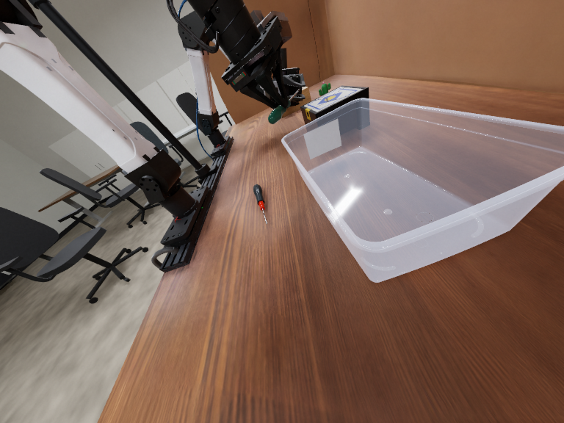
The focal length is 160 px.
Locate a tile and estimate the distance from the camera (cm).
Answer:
[339, 92], 45.5 cm

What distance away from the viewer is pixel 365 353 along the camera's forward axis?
15.5 cm

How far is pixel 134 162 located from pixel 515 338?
1.733ft

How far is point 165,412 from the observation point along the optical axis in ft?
0.601

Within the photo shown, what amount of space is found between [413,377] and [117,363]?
175.6 centimetres

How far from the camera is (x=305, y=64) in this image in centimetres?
105.6

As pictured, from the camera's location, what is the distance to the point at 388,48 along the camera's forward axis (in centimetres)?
60.5

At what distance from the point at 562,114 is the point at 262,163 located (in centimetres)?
57.7

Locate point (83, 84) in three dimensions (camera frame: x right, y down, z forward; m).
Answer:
(-0.312, -0.200, 0.257)

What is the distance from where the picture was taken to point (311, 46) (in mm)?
1003

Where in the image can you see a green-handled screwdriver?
(272,120)

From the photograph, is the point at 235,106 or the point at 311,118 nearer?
the point at 311,118

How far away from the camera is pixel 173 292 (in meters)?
0.303

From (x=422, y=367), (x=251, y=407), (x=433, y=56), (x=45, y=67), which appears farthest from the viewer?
(x=433, y=56)

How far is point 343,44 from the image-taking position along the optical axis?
2.887ft

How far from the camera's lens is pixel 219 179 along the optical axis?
59.9 cm

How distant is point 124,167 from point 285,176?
13.07 inches

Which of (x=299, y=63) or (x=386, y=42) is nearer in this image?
(x=386, y=42)

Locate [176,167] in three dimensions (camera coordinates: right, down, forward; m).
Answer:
(-0.240, -0.101, 0.373)
